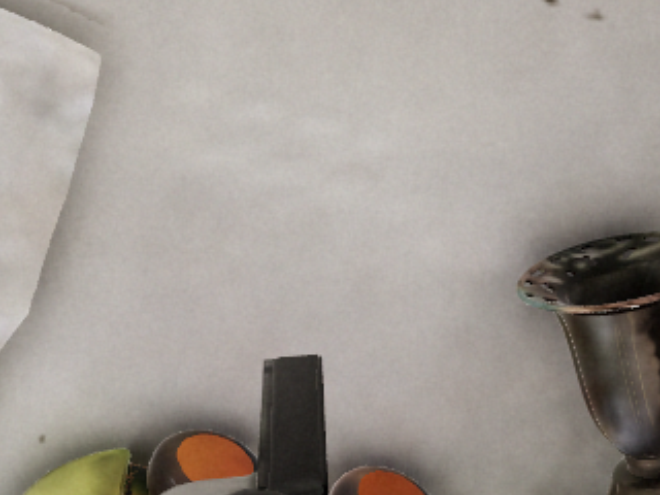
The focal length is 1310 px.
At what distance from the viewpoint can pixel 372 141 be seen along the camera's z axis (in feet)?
0.894

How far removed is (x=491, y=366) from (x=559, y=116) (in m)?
0.066

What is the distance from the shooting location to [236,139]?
27.1 centimetres

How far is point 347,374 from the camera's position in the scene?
306 mm

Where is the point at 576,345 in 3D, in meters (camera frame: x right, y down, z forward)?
(0.050, 0.020, 0.267)

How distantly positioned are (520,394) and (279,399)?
17.0 centimetres

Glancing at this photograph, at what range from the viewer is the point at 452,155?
0.275 m

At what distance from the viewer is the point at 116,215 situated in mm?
280

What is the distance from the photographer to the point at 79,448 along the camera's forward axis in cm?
31.5

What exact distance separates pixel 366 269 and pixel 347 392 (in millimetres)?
35

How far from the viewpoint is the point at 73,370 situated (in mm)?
302

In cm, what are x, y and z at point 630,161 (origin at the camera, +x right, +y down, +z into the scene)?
(6.3, -1.8, 27.8)

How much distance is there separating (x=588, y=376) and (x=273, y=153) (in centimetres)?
7.9

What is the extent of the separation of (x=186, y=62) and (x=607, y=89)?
85mm

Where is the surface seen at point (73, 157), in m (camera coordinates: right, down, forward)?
(-0.053, -0.019, 0.268)

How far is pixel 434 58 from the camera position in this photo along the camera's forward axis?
26.3cm

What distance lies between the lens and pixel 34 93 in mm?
259
